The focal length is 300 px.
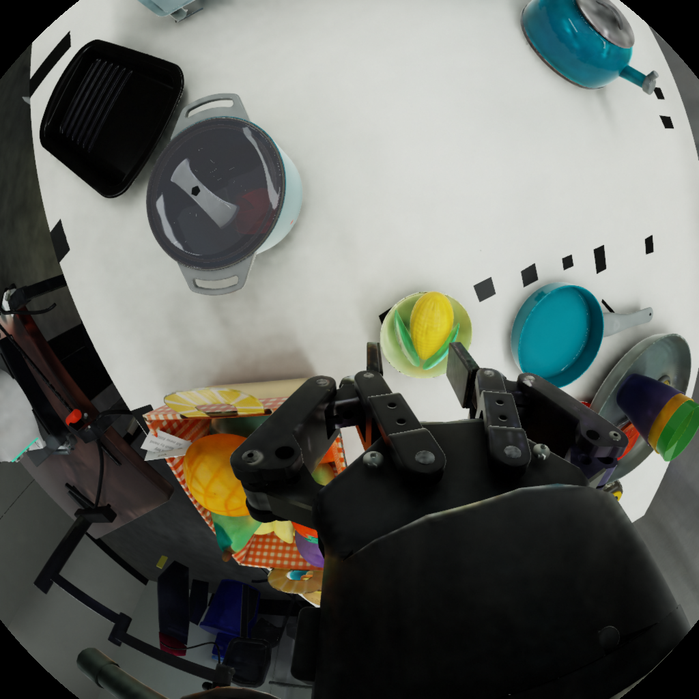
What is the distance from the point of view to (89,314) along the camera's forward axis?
29.9cm

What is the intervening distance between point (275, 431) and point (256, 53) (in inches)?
12.96

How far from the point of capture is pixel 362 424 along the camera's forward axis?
12.8 cm

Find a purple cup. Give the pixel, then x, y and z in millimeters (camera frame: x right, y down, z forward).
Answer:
(635, 405), at (349, 68, 250)

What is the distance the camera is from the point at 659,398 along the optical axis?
21.6 cm

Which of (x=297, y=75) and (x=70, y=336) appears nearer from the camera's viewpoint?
(x=297, y=75)

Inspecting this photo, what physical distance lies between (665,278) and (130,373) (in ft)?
2.366

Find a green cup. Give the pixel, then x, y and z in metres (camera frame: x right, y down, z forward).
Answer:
(669, 450), at (0.395, 0.124, 0.210)

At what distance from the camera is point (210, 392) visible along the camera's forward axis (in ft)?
0.628

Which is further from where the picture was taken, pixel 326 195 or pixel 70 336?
pixel 70 336

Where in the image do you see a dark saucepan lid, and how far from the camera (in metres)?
(214, 215), 0.167 metres

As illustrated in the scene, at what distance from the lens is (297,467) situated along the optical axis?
0.273 feet

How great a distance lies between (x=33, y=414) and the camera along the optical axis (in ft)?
1.014

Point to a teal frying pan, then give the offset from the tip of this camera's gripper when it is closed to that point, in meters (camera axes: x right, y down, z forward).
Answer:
(562,326), offset (0.193, -0.029, 0.102)

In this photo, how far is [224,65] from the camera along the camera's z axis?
0.614 feet

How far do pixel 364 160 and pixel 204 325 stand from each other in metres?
0.227

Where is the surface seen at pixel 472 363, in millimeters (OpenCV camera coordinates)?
(60, 7, 140)

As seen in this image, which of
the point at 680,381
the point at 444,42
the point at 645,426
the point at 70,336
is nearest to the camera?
the point at 444,42

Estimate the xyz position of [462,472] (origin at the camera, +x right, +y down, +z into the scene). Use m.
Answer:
(0.031, 0.034, 0.076)

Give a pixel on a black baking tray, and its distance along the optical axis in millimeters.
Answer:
[106,114], 195 millimeters

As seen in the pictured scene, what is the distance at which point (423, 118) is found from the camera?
0.685 ft

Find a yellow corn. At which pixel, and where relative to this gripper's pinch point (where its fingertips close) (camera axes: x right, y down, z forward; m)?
[437,337], offset (0.031, -0.014, 0.056)

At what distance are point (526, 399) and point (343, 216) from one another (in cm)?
21.0
